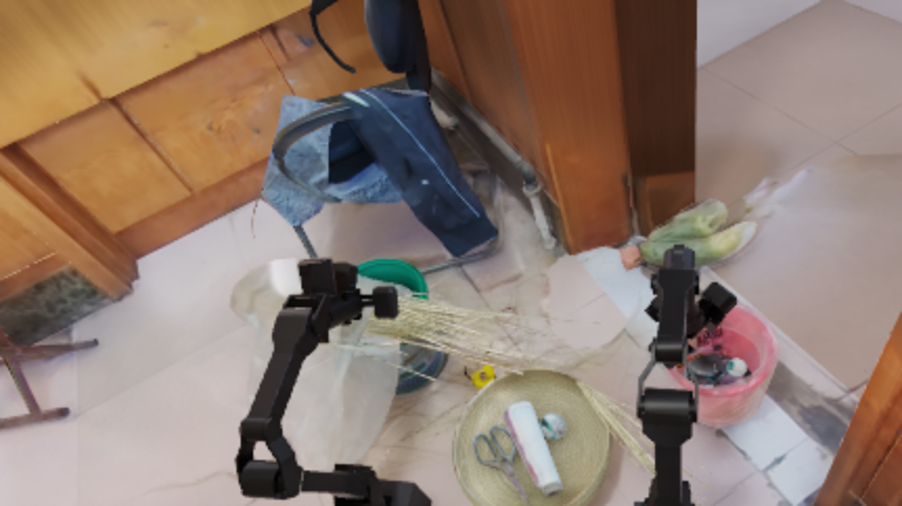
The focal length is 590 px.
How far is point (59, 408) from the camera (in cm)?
175.4
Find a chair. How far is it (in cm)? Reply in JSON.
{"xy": [296, 147], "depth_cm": 155.5}
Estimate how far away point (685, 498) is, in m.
0.961
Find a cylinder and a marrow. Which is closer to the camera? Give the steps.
Cylinder: pixel (522, 427), depth ≈ 131.0 cm
Marrow: pixel (700, 212), depth ≈ 157.3 cm
Comparison: 131.0 < 157.3
Answer: cylinder
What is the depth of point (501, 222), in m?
1.842
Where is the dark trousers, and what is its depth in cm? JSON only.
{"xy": [440, 185], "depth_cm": 134.8}
